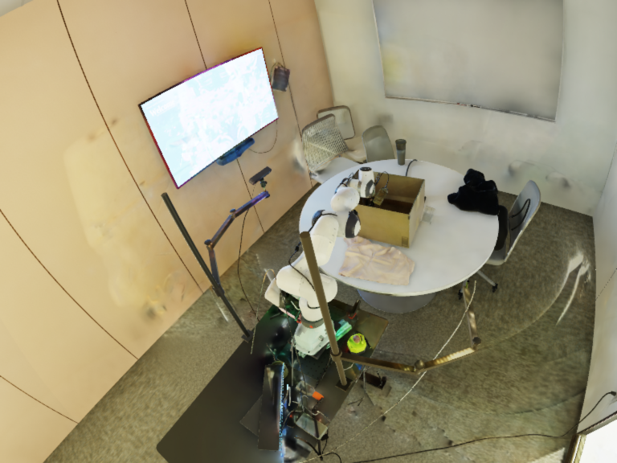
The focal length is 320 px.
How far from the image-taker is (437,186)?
220.2 cm

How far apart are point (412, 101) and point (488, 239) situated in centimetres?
195.0

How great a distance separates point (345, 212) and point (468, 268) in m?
0.826

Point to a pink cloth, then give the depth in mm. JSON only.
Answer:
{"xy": [377, 256], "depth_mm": 1790}

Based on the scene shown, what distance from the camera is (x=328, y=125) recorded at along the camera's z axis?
317.0 cm

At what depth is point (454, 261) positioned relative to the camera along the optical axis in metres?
1.665

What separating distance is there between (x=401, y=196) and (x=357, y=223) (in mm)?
762

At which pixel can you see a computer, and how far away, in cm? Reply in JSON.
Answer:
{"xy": [265, 426], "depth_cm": 112.1}

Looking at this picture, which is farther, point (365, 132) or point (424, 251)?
point (365, 132)

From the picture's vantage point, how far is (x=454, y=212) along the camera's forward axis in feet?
6.427

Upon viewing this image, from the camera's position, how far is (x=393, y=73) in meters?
2.935

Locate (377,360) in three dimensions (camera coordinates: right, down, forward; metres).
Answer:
(0.240, 0.446, 1.011)

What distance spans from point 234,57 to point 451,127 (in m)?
2.255

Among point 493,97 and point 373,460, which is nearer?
point 373,460

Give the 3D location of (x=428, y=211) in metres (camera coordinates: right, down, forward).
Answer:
(0.807, -0.138, 2.015)

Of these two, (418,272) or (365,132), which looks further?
(365,132)

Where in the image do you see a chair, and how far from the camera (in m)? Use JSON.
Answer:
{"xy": [324, 137], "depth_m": 3.203}

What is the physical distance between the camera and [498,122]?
2621 millimetres

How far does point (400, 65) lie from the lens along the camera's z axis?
282.8cm

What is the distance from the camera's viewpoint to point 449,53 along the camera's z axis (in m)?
2.454
